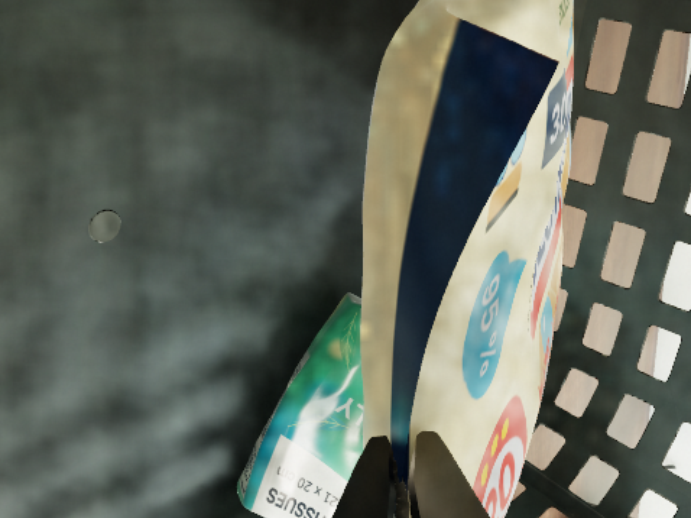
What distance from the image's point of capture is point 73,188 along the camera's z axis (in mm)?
163

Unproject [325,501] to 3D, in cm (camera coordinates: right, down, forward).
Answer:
(-0.6, 7.2, 22.0)

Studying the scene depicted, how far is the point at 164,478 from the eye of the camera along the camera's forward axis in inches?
8.51

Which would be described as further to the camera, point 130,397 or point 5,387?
point 130,397

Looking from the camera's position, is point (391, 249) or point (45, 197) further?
point (45, 197)

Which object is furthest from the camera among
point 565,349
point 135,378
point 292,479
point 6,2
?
point 565,349

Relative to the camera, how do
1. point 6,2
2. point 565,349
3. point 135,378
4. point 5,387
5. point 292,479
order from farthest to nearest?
point 565,349
point 292,479
point 135,378
point 5,387
point 6,2

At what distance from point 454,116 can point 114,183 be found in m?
0.121

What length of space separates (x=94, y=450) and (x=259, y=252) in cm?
6.8

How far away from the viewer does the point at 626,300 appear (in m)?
0.279

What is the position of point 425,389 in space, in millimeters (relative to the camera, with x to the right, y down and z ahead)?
(10, 16, 93)

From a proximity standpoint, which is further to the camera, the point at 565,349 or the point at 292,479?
the point at 565,349

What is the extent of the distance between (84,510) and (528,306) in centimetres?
13.2

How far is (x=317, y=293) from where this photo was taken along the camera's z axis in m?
0.235

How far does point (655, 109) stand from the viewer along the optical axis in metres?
0.254

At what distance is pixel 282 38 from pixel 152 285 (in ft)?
0.232

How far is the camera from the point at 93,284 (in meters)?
0.175

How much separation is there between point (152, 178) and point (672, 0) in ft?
0.588

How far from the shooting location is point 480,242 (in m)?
0.095

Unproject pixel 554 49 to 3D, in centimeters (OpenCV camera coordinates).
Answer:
(3.0, -3.0, 10.5)

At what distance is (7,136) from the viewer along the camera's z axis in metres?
0.149

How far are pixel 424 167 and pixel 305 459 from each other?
0.539 ft

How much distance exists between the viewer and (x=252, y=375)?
227mm
